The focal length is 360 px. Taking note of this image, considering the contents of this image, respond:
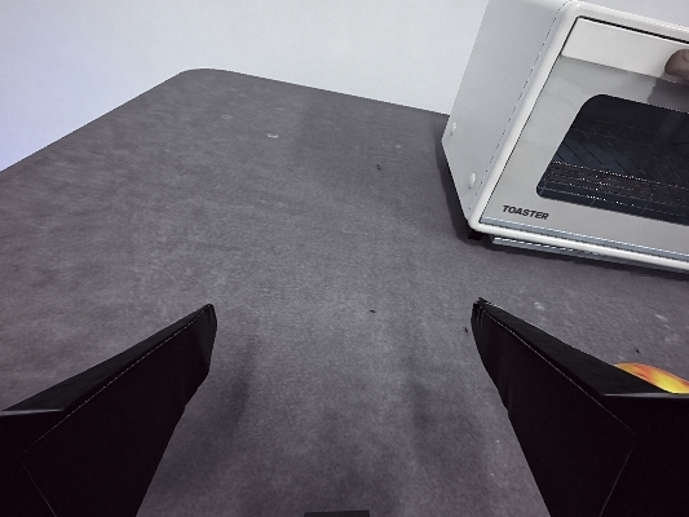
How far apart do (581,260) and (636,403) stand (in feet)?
1.18

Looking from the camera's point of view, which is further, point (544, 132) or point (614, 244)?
point (614, 244)

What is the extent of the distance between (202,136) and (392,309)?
323mm

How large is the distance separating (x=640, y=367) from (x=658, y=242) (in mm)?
195

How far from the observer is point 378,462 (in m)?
0.19

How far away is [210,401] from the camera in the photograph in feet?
0.66

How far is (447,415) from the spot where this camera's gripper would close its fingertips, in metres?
0.13

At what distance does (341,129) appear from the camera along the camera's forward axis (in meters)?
0.53

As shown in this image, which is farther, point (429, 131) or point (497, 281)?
point (429, 131)

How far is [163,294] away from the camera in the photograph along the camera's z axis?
0.25m

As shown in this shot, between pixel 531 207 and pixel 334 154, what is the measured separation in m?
0.25

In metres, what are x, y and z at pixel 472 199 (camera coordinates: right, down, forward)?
(0.119, -0.054, 0.325)

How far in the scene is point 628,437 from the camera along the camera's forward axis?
0.06 m

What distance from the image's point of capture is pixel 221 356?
0.22 metres

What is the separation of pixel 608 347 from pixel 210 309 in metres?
0.30

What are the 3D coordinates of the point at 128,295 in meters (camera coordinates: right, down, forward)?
(-0.144, 0.025, 0.247)

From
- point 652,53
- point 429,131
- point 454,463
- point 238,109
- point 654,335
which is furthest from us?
point 429,131

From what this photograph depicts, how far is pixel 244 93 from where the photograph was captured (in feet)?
1.87

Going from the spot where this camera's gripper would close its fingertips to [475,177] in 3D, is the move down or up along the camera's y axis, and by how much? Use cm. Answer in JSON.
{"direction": "up", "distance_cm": 9.6}

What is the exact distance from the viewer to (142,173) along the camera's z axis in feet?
1.18

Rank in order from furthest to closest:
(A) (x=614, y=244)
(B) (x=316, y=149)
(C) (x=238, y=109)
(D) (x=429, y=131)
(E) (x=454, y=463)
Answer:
(D) (x=429, y=131) > (C) (x=238, y=109) > (B) (x=316, y=149) > (A) (x=614, y=244) > (E) (x=454, y=463)

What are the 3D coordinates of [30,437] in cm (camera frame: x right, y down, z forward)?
(-5.5, 3.1, 6.5)

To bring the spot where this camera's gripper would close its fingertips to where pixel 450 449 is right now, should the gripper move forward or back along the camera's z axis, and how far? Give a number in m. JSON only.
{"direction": "forward", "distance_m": 0.070}

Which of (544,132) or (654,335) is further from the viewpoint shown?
(654,335)

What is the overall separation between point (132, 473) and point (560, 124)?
315mm

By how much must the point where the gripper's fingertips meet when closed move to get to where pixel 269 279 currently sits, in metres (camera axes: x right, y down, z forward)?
(-0.056, -0.004, 0.148)

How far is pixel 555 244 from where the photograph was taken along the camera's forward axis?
328mm
